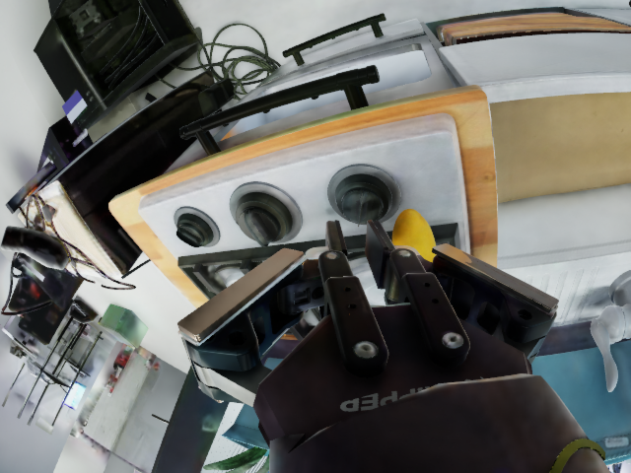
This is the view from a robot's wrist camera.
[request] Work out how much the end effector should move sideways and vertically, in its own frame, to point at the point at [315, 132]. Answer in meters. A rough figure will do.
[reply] 0.02 to the left, then 0.05 up
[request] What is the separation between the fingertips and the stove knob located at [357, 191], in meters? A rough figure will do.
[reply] 0.03
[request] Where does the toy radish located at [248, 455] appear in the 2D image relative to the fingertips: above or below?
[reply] below
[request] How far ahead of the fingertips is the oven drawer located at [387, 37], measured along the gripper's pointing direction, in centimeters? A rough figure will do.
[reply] 37
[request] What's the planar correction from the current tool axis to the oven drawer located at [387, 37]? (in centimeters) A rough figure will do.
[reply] 12 to the right, then 18 up
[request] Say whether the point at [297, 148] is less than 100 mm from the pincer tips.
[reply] yep
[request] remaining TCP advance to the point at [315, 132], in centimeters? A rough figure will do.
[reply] 5
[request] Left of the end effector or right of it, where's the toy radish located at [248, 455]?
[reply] left
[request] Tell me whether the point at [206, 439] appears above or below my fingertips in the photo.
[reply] below
